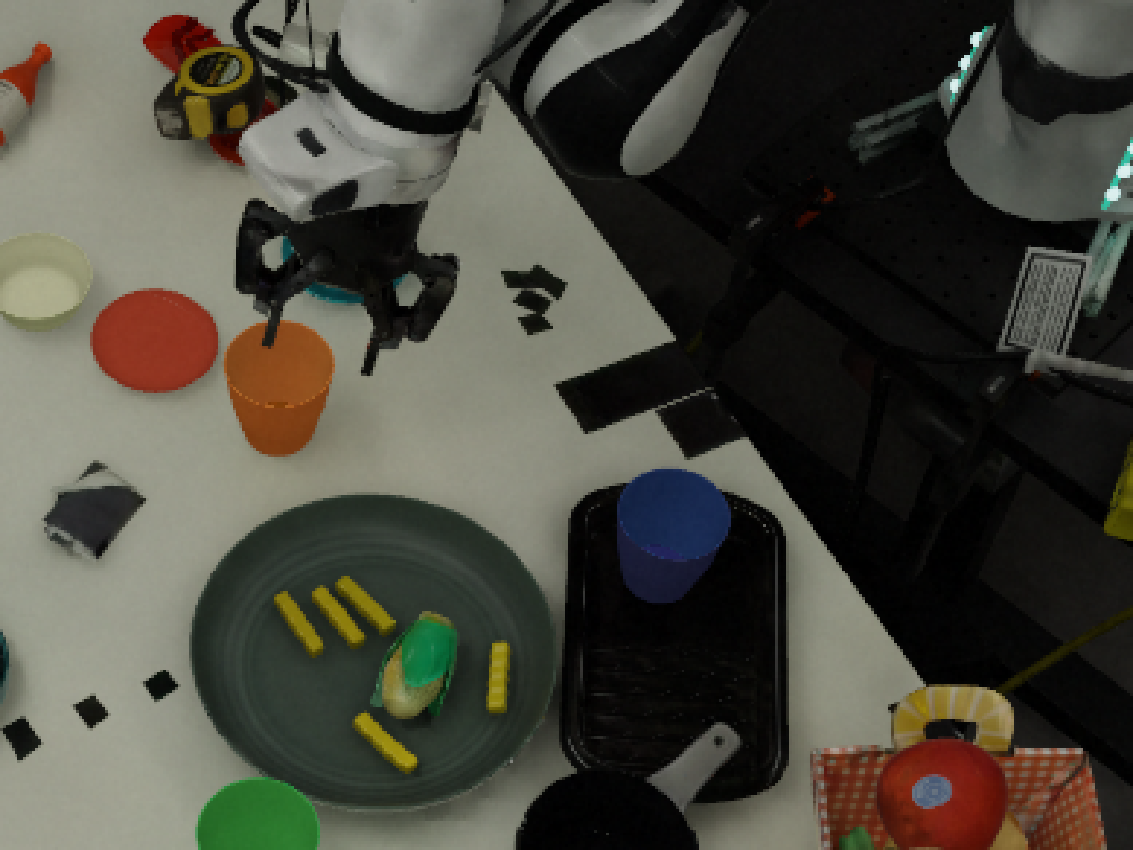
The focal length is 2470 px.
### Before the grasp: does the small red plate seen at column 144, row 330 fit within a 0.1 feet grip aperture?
no

